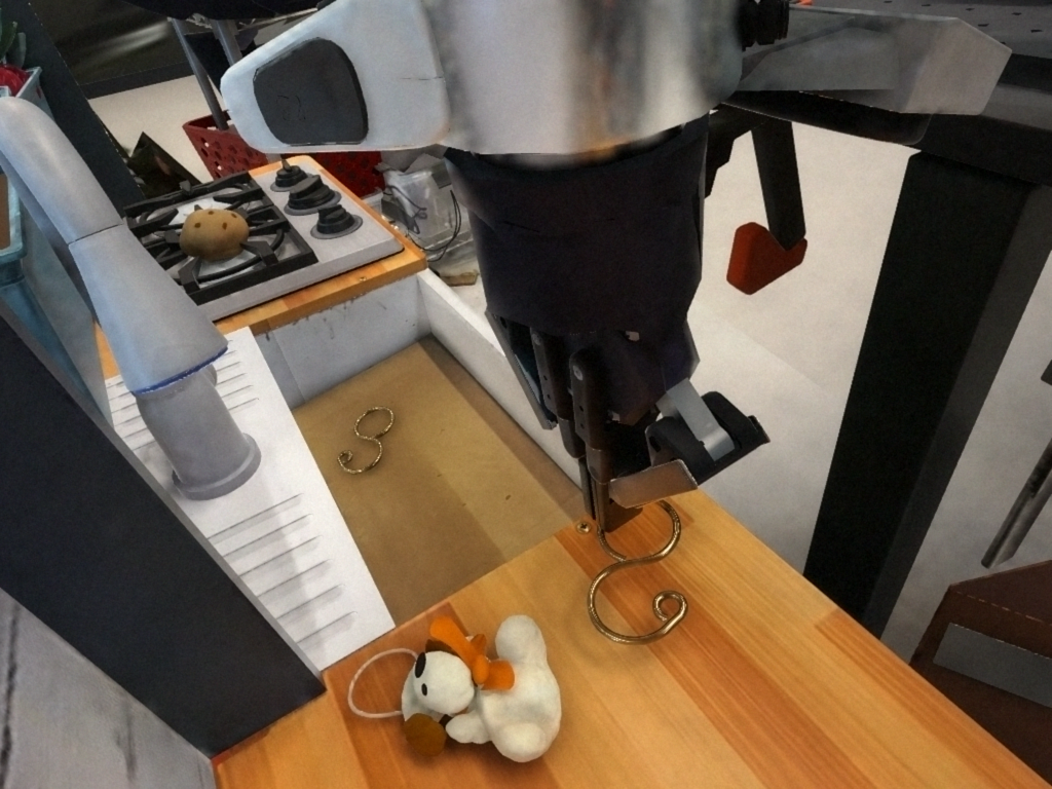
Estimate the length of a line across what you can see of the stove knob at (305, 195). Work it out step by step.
True span ≈ 4.5 cm
Opposite edges: (287, 205), (327, 185)
Apparent span = sqrt((327 - 287)^2 + (205 - 185)^2) = 45 px
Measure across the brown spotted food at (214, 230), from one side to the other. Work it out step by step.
True span ≈ 4.5 cm
Opposite edges: (214, 208), (214, 259)
Apparent span = 259 - 208 = 51 px
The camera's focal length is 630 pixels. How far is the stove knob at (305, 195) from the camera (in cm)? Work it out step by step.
Depth = focal length * true span / apparent span = 630 * 4.5 / 45 = 63.0 cm
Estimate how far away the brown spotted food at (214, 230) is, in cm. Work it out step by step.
Depth = focal length * true span / apparent span = 630 * 4.5 / 51 = 55.6 cm
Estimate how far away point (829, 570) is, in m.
0.619
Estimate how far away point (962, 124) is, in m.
0.273
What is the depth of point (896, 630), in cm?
84.1
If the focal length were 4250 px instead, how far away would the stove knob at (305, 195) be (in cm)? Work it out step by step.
Depth = focal length * true span / apparent span = 4250 * 4.5 / 45 = 425.0 cm
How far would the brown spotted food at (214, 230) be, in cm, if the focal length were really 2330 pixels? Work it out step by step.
Depth = focal length * true span / apparent span = 2330 * 4.5 / 51 = 205.6 cm
